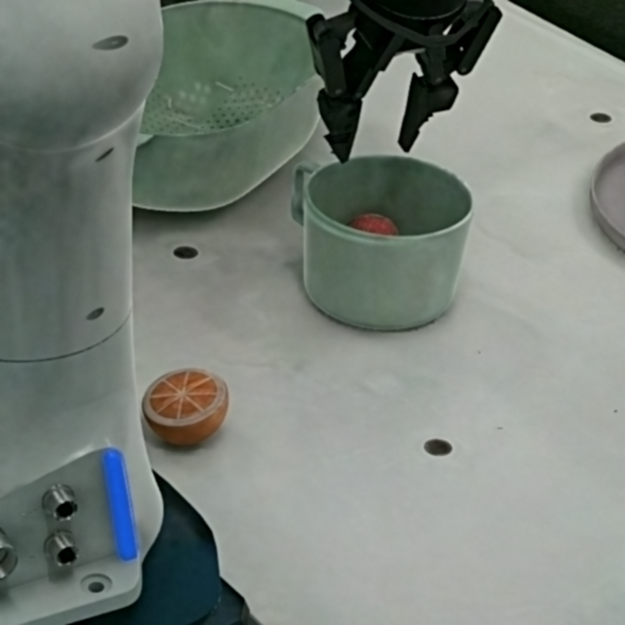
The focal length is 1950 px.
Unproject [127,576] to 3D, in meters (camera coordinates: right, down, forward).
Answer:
(-0.098, 0.140, 1.037)

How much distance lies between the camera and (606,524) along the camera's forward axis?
1261 millimetres

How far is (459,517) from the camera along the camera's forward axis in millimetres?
1260

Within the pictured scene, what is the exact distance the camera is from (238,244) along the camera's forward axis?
152.9 centimetres

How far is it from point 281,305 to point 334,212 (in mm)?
88

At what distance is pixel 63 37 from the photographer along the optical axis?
802 mm

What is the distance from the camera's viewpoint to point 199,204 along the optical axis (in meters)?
1.525

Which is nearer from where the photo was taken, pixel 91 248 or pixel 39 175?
pixel 39 175

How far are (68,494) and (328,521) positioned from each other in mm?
286

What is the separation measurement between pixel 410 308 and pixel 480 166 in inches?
10.78

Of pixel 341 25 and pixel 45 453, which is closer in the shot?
pixel 45 453

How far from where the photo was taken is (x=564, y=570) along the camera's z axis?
4.005ft

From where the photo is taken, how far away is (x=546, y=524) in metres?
1.258

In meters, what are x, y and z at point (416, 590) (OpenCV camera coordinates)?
(0.064, 0.170, 1.197)

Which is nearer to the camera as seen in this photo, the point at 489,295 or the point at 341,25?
the point at 341,25

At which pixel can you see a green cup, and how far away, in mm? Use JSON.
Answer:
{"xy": [407, 281], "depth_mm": 1407}

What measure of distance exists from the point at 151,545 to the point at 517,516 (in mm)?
272

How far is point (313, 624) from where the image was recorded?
1167mm
